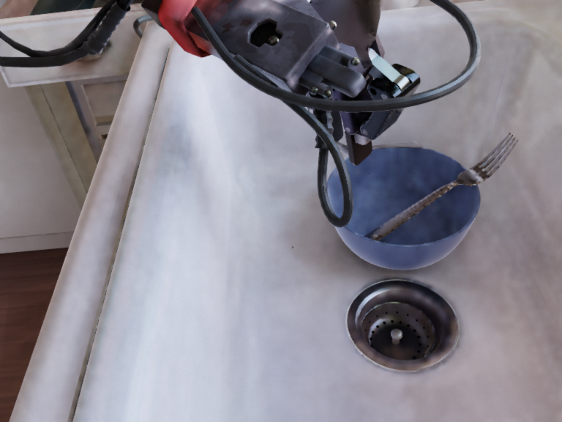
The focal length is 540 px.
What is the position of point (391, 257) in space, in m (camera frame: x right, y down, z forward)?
(0.115, 0.048, 0.566)

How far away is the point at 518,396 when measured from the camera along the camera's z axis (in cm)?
49.3

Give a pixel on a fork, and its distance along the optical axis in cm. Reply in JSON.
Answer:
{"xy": [377, 235], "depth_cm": 62.3}

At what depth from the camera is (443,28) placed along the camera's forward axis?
623mm

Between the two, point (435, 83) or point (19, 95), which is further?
point (19, 95)

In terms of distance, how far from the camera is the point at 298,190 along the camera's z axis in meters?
0.718

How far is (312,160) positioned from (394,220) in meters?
0.151

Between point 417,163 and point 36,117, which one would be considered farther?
point 36,117

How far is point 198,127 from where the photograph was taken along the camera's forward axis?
542mm

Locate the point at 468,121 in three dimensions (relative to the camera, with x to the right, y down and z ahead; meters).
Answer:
(0.238, -0.114, 0.690)

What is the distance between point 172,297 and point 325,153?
0.565 feet

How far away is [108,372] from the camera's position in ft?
1.025

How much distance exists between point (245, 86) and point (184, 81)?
11.2 centimetres

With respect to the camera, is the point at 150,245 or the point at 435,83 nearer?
the point at 150,245

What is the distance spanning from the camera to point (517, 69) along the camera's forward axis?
2.043ft

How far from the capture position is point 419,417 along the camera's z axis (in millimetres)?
488

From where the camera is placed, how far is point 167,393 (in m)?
0.339

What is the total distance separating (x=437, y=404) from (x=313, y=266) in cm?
20.5
